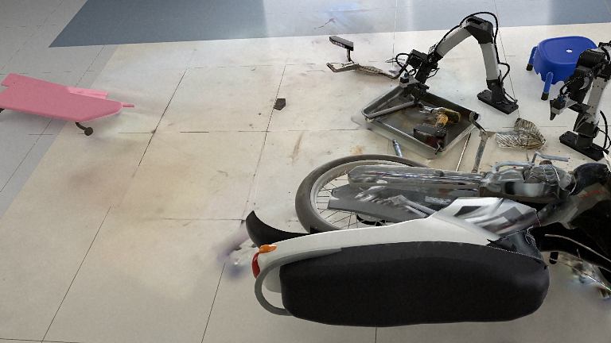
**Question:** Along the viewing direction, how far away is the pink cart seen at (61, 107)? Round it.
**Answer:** ~3.1 metres

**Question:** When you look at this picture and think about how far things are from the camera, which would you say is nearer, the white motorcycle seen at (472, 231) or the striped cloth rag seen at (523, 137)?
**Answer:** the white motorcycle

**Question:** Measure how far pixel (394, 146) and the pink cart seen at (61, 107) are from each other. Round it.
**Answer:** ~1.7 metres

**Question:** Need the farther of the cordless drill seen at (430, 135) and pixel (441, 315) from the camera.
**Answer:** the cordless drill seen at (430, 135)

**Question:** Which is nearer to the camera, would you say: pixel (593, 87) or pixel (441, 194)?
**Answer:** pixel (441, 194)

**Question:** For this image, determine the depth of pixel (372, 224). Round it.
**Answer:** ~2.1 metres

